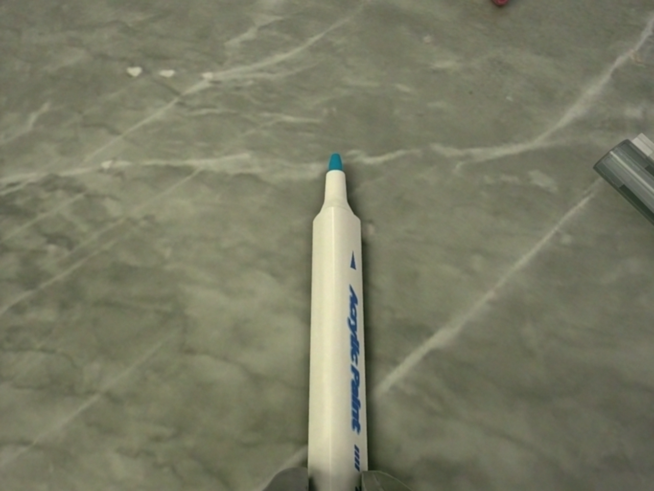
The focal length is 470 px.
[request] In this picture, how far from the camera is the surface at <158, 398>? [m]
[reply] Depth: 0.114 m.
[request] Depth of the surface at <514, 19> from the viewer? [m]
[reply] It's about 0.163 m away.
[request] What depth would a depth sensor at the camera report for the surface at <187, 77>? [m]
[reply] That's 0.153 m.
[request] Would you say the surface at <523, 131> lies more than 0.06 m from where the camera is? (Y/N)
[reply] Y
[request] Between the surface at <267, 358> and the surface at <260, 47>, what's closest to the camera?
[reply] Should be the surface at <267, 358>.
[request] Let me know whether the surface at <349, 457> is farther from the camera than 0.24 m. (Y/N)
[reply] N
